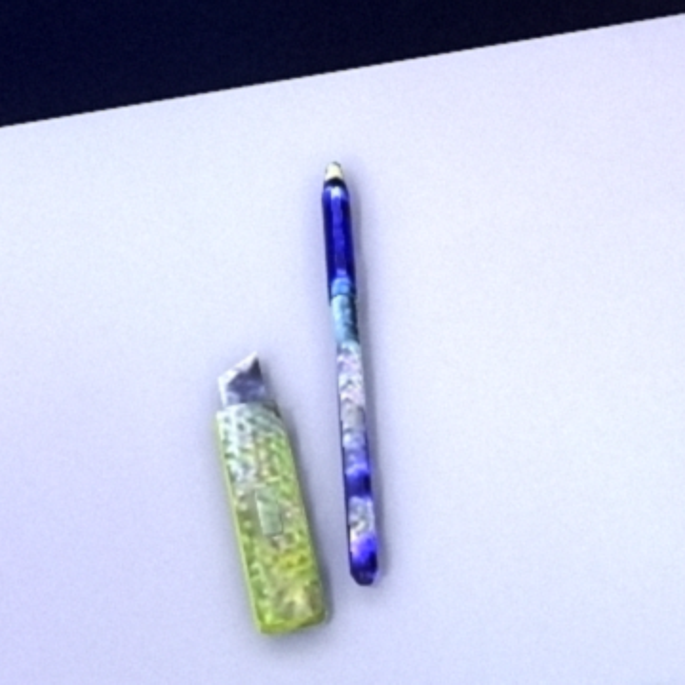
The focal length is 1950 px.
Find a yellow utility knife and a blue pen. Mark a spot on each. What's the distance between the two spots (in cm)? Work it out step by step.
Yellow utility knife: pixel (244, 432), depth ~ 58.4 cm
Blue pen: pixel (354, 370), depth ~ 59.5 cm
Offset in the image plane ~ 3.8 cm
Depth offset = 59.5 - 58.4 = 1.1 cm
Distance = sqrt(offset in the image plane**2 + depth offset**2) = sqrt(3.8**2 + 1.1**2) = 4.0 cm
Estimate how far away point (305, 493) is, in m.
0.580
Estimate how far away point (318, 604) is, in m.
0.550
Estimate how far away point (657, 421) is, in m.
0.588
